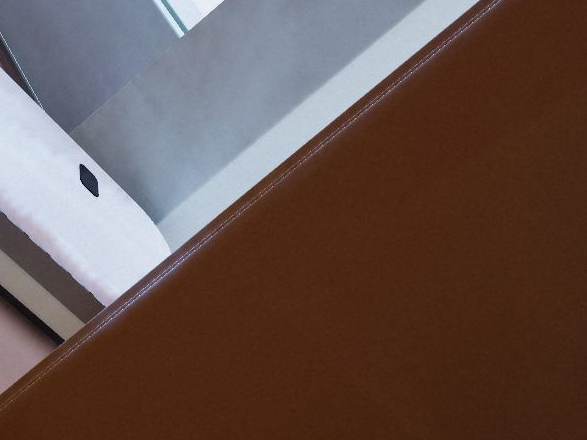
How far does the camera sit from pixel 332,367, in centimeters? Round it.
Answer: approximately 11 cm
How far back from the lens is pixel 440,38, in centimeters? Round it.
Answer: approximately 14 cm
Which is farther from the spot the photo was taken from, pixel 541,273 or pixel 89,253?
Answer: pixel 89,253
